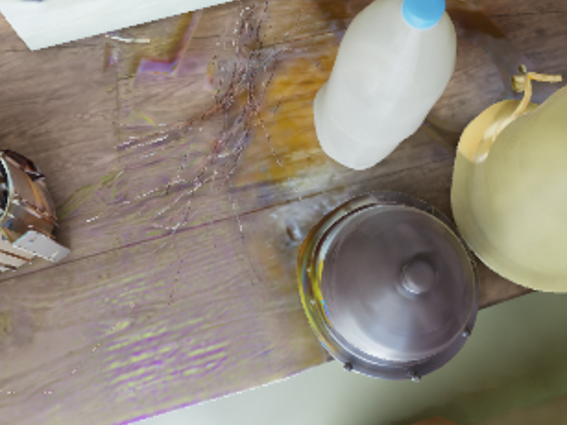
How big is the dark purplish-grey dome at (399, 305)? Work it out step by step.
Real size ≈ 19.6 cm
Opposite edges: (347, 200), (432, 371)
Size in pixels = sqrt((432 - 347)^2 + (371 - 200)^2) = 191 px
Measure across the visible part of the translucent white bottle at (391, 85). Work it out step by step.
Real size ≈ 9.4 cm
Opposite edges: (336, 58), (431, 106)
Size in pixels = sqrt((431 - 336)^2 + (106 - 58)^2) = 106 px
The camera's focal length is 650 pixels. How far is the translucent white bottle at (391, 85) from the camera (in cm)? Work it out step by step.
Distance from the camera = focal length * real size / size in pixels = 650 * 9.4 / 106 = 57.6 cm
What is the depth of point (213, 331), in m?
0.699
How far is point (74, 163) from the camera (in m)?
0.738
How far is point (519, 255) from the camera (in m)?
0.715
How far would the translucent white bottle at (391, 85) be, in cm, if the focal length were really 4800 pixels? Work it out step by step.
Distance from the camera = focal length * real size / size in pixels = 4800 * 9.4 / 106 = 425.7 cm
